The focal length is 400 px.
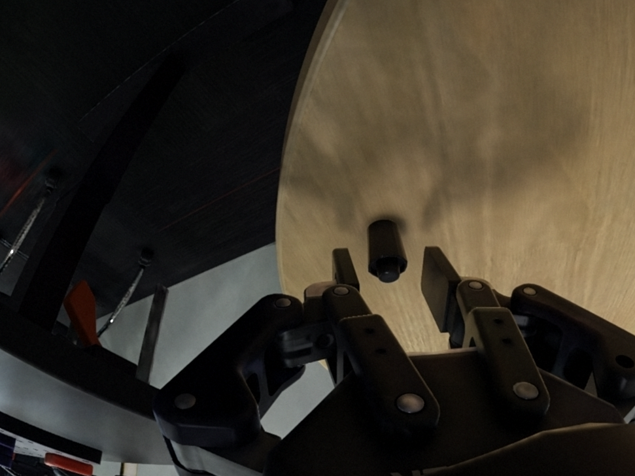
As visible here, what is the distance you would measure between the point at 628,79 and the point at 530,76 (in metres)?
0.048

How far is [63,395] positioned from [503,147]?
0.217 meters

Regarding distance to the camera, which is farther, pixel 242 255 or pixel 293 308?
pixel 242 255

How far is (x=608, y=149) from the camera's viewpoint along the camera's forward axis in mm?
149

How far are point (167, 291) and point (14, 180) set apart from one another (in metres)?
1.016

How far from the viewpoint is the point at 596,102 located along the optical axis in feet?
0.430

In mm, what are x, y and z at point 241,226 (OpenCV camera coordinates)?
(-234, -35, 1217)

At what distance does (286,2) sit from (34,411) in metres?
0.712

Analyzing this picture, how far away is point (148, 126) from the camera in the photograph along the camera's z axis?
583 millimetres

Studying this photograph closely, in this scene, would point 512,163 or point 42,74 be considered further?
point 42,74

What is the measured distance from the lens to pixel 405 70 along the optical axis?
12.8 cm

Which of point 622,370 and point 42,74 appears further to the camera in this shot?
point 42,74

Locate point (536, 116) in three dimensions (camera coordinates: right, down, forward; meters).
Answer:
(0.088, -0.050, 0.139)

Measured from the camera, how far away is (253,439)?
0.255ft

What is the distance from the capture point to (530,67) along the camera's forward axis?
0.403ft

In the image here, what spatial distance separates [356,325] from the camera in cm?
9.9

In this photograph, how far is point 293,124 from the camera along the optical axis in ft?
0.482
